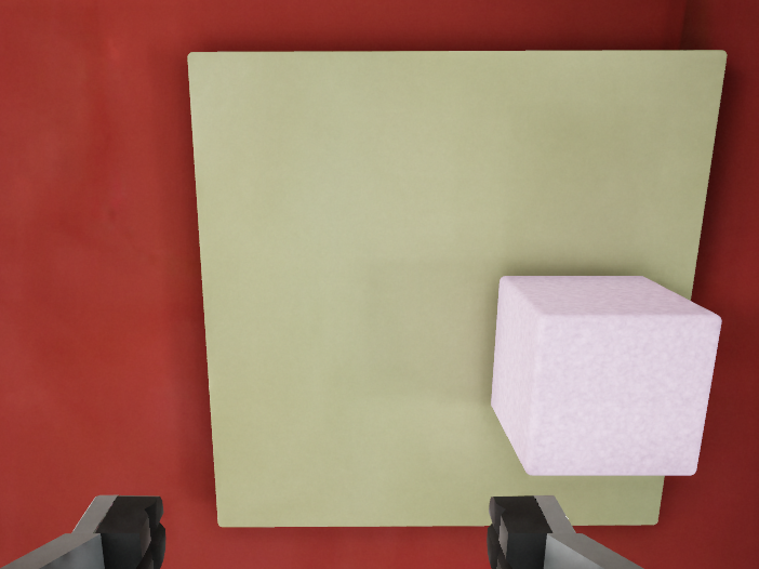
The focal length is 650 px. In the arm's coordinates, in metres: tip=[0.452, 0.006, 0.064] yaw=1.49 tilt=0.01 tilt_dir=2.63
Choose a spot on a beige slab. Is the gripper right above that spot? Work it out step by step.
Beige slab: pixel (313, 246)
Where the gripper would land: (333, 351)
Error right in the image ≈ -0.008 m
Error up in the image ≈ 0.045 m
Image right, in the arm's axes = (cos(yaw), sin(yaw)) = (cos(1.49), sin(1.49)) = (0.081, 0.997)
Image up, in the arm's axes = (-sin(yaw), cos(yaw)) = (-0.997, 0.081)
Move = error right · image right + error up · image up = -0.008 · (0.081, 0.997) + 0.045 · (-0.997, 0.081) = (-0.046, -0.004) m
Goal = tip + move = (0.452, 0.006) + (-0.046, -0.004) = (0.406, 0.002) m
Distance to move = √((-0.046)² + (-0.004)²) = 0.046 m
Lined up (within 0.02 m)? 0.046 ≥ 0.02, so no
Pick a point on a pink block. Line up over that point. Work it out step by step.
Pink block: pixel (585, 393)
Where the gripper would land: (333, 351)
Error right in the image ≈ 0.085 m
Error up in the image ≈ 0.007 m (measured parallel to the ground, though from here the point appears below the landing spot)
Image right, in the arm's axes = (cos(yaw), sin(yaw)) = (cos(1.49), sin(1.49)) = (0.081, 0.997)
Image up, in the arm's axes = (-sin(yaw), cos(yaw)) = (-0.997, 0.081)
Move = error right · image right + error up · image up = 0.085 · (0.081, 0.997) + 0.007 · (-0.997, 0.081) = (0.000, 0.085) m
Goal = tip + move = (0.452, 0.006) + (0.000, 0.085) = (0.452, 0.091) m
Distance to move = √(0.000² + 0.085²) = 0.085 m
Lined up before the move (within 0.02 m)? 0.085 ≥ 0.02, so no
